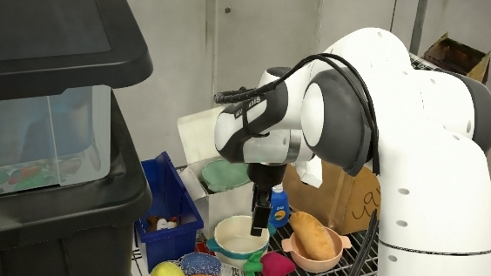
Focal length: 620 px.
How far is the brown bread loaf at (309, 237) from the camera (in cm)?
140.1
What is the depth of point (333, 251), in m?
1.384
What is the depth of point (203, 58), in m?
2.251
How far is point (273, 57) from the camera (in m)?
2.388
